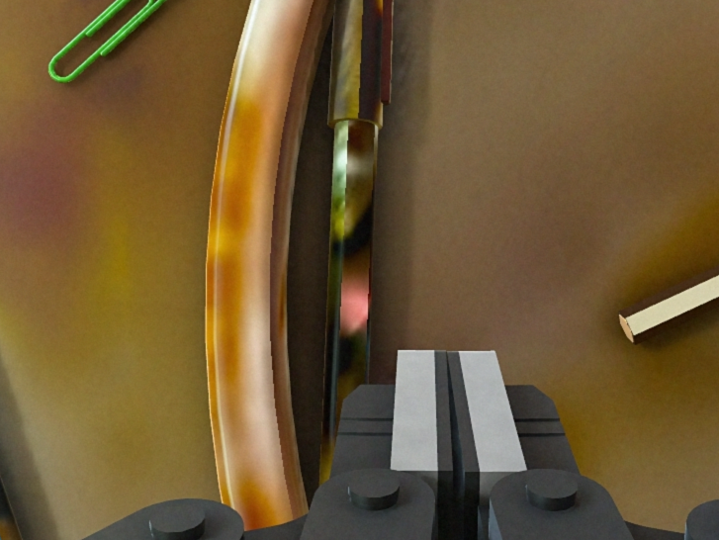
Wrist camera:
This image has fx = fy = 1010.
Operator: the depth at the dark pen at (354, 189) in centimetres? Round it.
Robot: 21 centimeters
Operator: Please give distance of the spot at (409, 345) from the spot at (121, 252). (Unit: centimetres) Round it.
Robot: 7 centimeters
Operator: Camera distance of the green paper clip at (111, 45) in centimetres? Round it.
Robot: 25 centimeters
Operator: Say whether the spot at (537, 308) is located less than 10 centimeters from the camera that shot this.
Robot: No
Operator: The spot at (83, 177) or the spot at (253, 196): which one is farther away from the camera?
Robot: The spot at (83, 177)
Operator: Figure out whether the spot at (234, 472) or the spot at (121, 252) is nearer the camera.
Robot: The spot at (234, 472)
